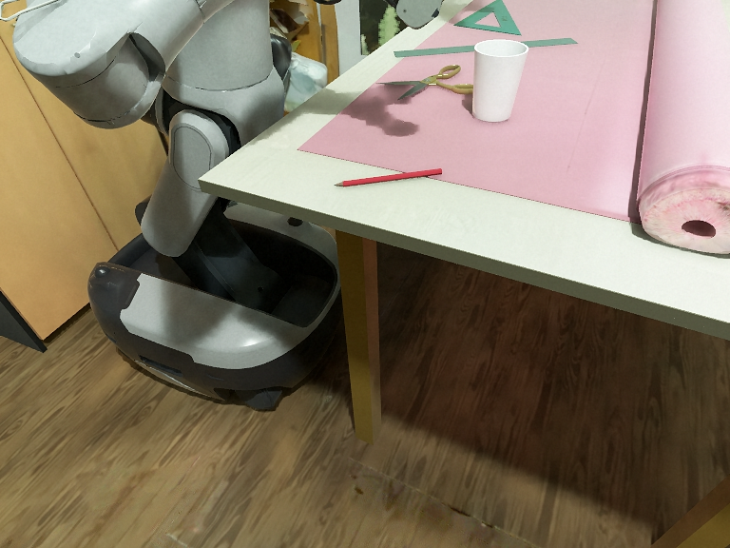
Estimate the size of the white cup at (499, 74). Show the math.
Actual size ≈ 12.9 cm
Opposite edges: (498, 121), (501, 39)
Size in pixels = sqrt((501 - 498)^2 + (121 - 39)^2) = 82 px
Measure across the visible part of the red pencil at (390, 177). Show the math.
Actual size ≈ 15.7 cm
Opposite edges: (333, 185), (441, 171)
Size in pixels = sqrt((441 - 333)^2 + (185 - 171)^2) = 109 px
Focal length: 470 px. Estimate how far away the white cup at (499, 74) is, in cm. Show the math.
Distance from the camera = focal length * actual size / size in pixels = 470 * 12.9 / 82 = 73.9 cm
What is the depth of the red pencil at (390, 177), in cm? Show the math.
Distance from the camera = focal length * actual size / size in pixels = 470 * 15.7 / 109 = 67.7 cm
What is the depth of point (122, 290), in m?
1.32
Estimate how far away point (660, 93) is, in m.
0.72
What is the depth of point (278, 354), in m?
1.25
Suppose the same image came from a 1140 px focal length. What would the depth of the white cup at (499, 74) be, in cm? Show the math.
Distance from the camera = focal length * actual size / size in pixels = 1140 * 12.9 / 82 = 179.3 cm
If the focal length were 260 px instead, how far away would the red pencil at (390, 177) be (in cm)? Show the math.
Distance from the camera = focal length * actual size / size in pixels = 260 * 15.7 / 109 = 37.4 cm
